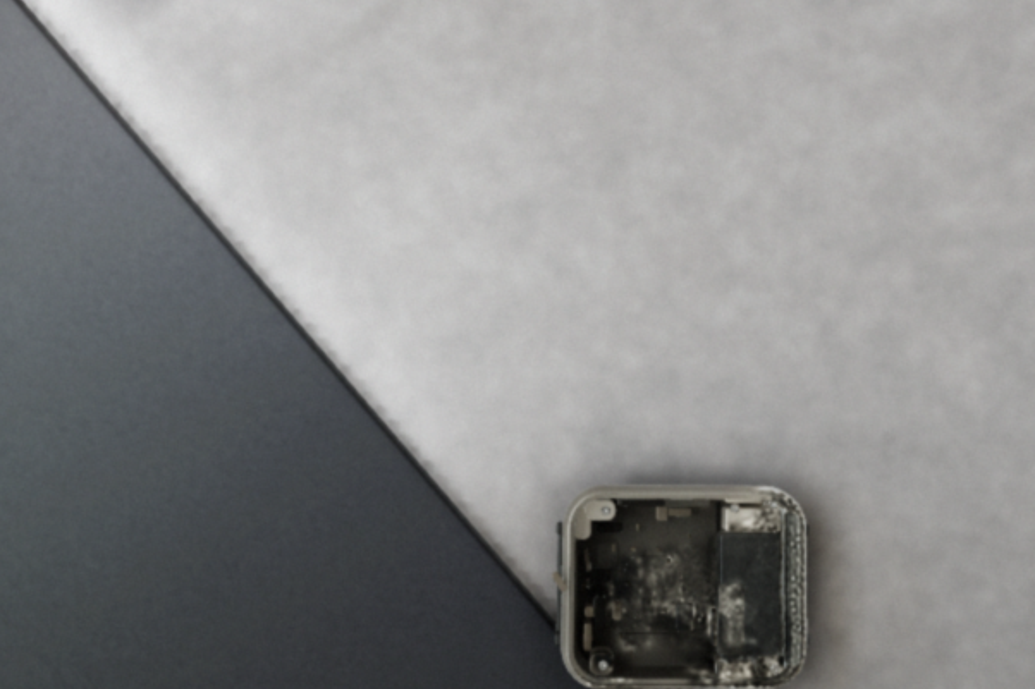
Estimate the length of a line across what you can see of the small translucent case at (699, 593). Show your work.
Physical span ≈ 4.4 cm
Endpoints: (557, 593), (805, 593)
Apparent span = 805 - 557 = 248 px
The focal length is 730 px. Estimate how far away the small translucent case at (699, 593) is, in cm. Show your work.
Depth = focal length × physical span / apparent span = 730 × 4.4 / 248 = 13.0 cm
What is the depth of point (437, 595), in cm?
13.9
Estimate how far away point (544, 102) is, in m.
0.143
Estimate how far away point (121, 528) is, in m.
0.139
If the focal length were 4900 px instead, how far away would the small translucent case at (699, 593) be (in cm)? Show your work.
Depth = focal length × physical span / apparent span = 4900 × 4.4 / 248 = 86.9 cm
